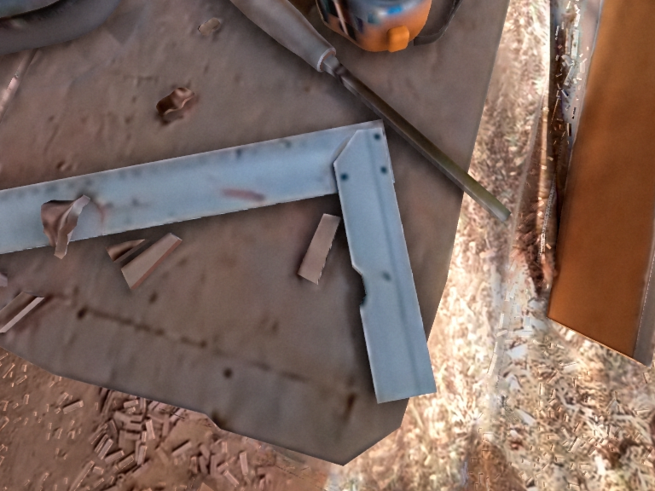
Operator: For this image, determine the depth of the brown handled file located at <266, 13>. Roughly is fine.
Robot: That's 20 cm.
Operator: For this image, determine the depth of the spot at <362, 189>. Roughly is fine.
Robot: That's 18 cm.
Operator: For this image, determine the depth of the wood offcut located at <19, 304>. Roughly is fine.
Robot: That's 20 cm.
Operator: For this image, determine the depth of the orange wooden plank located at <603, 301>. Roughly is fine.
Robot: That's 61 cm.
